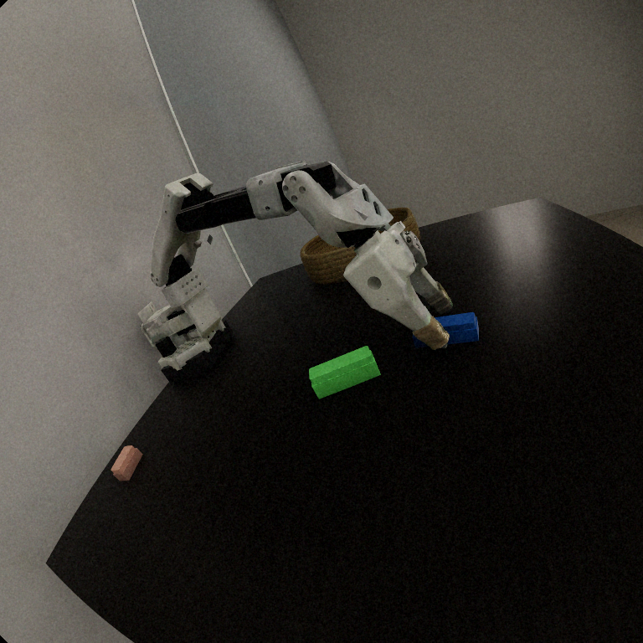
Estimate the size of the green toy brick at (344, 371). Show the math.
Actual span: about 5.6 cm
Edge pixels: (311, 385), (374, 359)
Span in the image = sqrt((374 - 311)^2 + (385 - 359)^2) = 68 px
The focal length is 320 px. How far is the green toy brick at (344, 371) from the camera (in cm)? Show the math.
Depth = focal length * actual span / span in the image = 320 * 5.6 / 68 = 26.4 cm
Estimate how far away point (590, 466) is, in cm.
12.2
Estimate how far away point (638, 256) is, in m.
0.245
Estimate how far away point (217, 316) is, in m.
0.403
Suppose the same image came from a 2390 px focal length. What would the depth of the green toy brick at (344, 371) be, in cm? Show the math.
Depth = focal length * actual span / span in the image = 2390 * 5.6 / 68 = 196.8 cm
